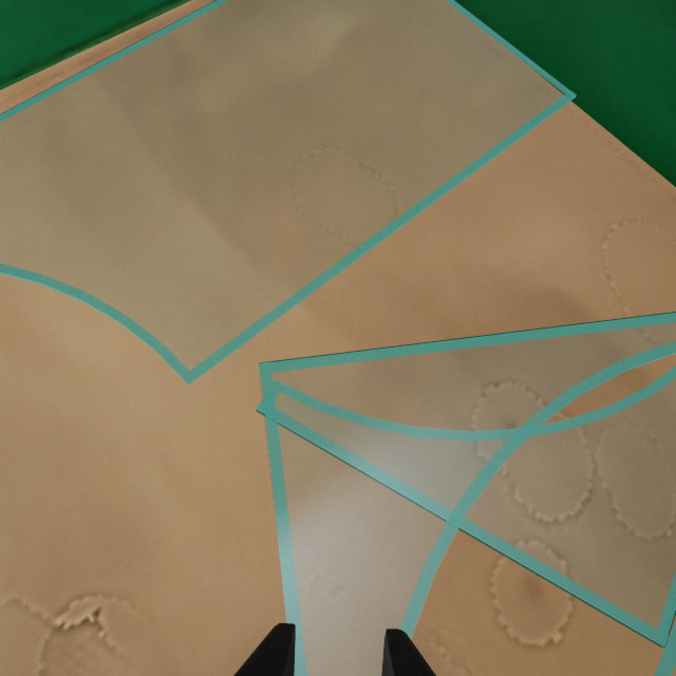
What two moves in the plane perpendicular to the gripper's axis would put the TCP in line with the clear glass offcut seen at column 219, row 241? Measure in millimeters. Left by 34 mm, up by 61 mm
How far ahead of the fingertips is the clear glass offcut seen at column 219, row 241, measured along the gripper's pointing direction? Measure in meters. 0.075 m
